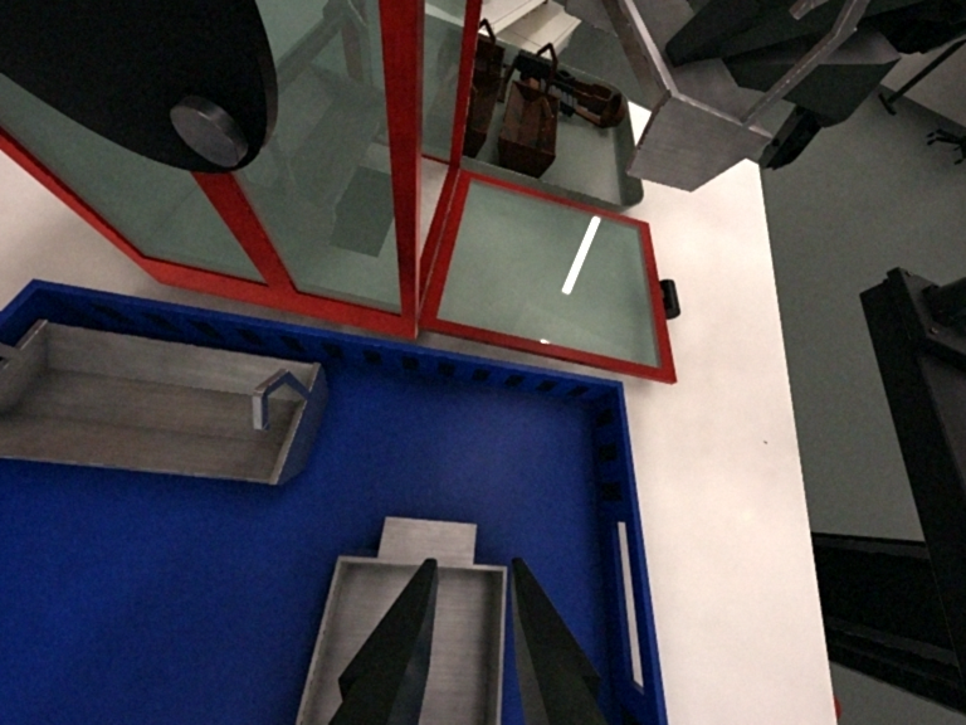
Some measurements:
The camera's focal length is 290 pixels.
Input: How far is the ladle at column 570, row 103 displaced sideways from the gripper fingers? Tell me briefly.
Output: Best guess: 103 millimetres to the right.
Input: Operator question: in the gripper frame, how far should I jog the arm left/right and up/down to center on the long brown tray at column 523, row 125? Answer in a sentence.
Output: Go 44 millimetres to the right and 229 millimetres up.
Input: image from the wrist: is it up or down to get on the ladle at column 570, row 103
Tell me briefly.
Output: Up, in the image.
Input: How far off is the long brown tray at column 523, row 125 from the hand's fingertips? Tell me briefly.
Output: 372 millimetres.
